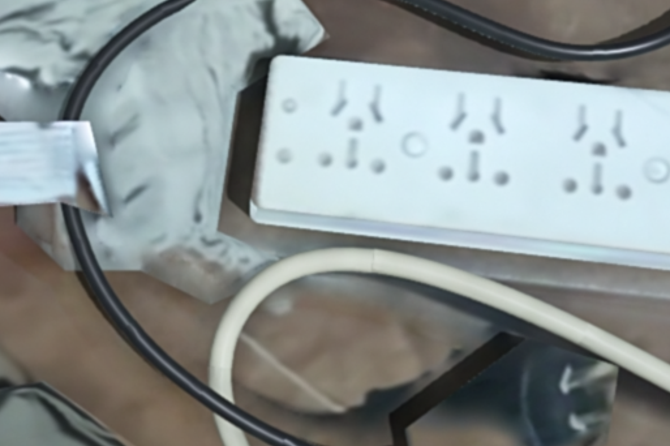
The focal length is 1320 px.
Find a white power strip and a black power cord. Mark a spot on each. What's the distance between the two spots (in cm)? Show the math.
White power strip: at (630, 210), depth ≈ 47.2 cm
Black power cord: at (549, 395), depth ≈ 46.5 cm
Gap in the image plane ≈ 7.2 cm
Depth gap = 47.2 − 46.5 = 0.7 cm
Straight-line distance = √(gap in the image plane² + depth gap²) = √(7.2² + 0.7²) = 7.2 cm
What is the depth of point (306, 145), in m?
0.483
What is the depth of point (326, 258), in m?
0.478
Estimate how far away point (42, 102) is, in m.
0.510
